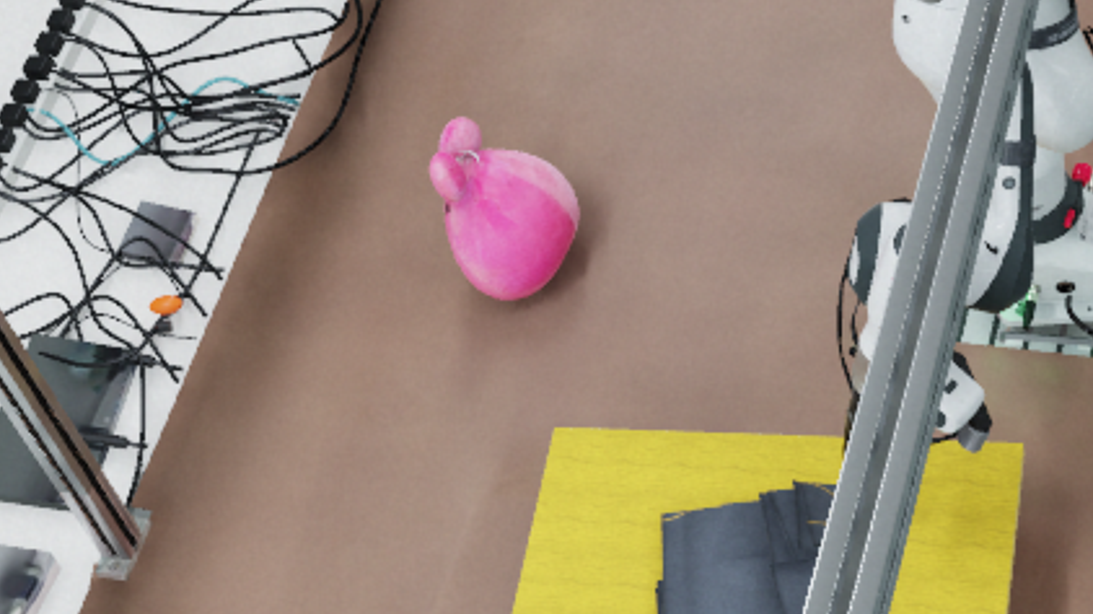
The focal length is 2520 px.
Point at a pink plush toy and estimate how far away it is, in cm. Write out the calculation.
Position in the image: (516, 242)
Edge pixels: (432, 182), (564, 254)
Apparent size = √((564 - 432)² + (254 - 182)²) = 150 px
True size ≈ 18.8 cm
Depth = focal length × true size / apparent size = 2520 × 18.8 / 150 = 315.8 cm
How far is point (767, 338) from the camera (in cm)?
301.2
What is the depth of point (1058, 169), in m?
2.803
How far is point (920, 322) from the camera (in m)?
1.532
